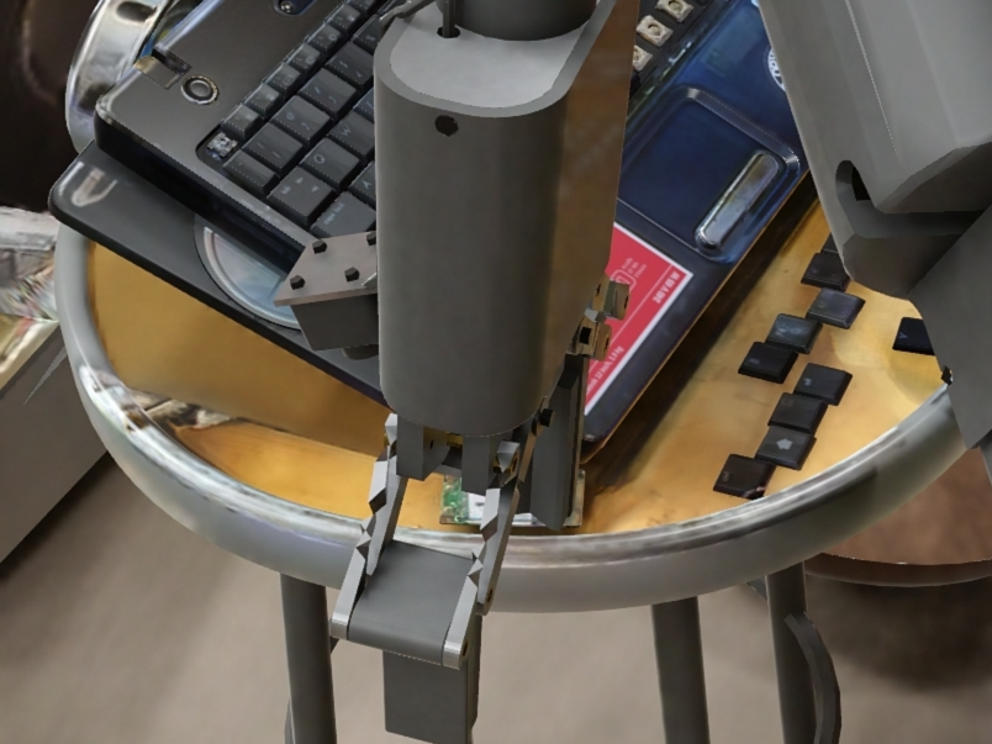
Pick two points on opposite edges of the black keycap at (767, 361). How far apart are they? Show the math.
Physical size ≈ 1.8 cm
Endpoints: (745, 356), (791, 368)
Size in the image = √((791 − 745)² + (368 − 356)²) = 48 px
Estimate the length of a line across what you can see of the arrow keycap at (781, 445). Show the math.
Physical size ≈ 1.7 cm
Endpoints: (762, 439), (808, 455)
Size in the image = √((808 − 762)² + (455 − 439)²) = 49 px
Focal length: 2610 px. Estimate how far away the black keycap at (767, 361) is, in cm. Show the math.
Depth = focal length × physical size ÷ size in the image = 2610 × 1.8 ÷ 48 = 97.9 cm
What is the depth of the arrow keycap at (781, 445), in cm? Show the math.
Depth = focal length × physical size ÷ size in the image = 2610 × 1.7 ÷ 49 = 90.6 cm
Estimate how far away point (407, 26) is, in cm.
58.3
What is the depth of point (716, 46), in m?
1.017
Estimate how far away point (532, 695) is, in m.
1.567
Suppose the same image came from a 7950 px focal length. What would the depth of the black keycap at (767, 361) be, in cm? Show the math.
Depth = focal length × physical size ÷ size in the image = 7950 × 1.8 ÷ 48 = 298.1 cm
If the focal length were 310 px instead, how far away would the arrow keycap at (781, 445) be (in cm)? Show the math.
Depth = focal length × physical size ÷ size in the image = 310 × 1.7 ÷ 49 = 10.8 cm
